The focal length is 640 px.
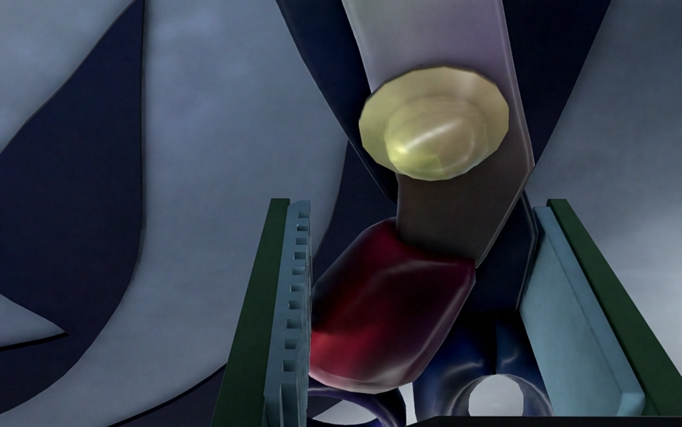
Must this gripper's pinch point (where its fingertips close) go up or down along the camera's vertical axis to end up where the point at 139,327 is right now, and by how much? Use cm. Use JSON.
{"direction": "down", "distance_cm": 4.8}

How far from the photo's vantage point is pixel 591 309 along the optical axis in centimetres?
9.4

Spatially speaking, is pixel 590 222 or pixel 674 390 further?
pixel 590 222

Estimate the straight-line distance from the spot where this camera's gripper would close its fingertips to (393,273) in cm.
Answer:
2.0

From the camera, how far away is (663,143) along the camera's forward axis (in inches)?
8.79

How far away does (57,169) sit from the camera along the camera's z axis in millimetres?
226

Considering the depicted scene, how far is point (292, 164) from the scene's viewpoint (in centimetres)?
23.0

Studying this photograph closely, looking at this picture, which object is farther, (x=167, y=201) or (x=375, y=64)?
(x=167, y=201)

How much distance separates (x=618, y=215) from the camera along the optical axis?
251mm

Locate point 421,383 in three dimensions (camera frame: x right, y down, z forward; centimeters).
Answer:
(1.8, 3.7, 14.0)

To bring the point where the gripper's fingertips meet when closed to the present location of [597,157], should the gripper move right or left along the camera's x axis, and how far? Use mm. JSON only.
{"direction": "right", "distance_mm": 77}

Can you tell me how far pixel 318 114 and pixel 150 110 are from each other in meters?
0.06

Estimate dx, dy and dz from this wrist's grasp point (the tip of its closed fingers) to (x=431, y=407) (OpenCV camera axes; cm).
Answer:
(0.5, 3.5, 1.5)

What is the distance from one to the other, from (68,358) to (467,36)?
0.31m

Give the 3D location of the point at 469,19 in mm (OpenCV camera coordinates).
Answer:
(15, -22, 74)

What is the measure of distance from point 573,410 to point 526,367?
0.03 meters

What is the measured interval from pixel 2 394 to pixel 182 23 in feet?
0.89

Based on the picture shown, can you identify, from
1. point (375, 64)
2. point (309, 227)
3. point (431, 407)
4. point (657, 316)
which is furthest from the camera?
point (657, 316)

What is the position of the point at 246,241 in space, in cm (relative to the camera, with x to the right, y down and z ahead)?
(-3.9, 1.2, 26.2)

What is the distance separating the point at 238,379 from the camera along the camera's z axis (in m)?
0.08

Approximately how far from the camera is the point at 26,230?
0.822ft

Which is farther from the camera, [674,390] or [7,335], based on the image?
[7,335]

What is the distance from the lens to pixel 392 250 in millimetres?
105

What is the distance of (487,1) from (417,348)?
68 millimetres

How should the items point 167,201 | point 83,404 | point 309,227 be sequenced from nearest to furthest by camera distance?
point 309,227 < point 167,201 < point 83,404

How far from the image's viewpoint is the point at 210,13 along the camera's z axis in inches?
7.26

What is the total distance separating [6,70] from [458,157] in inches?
6.78
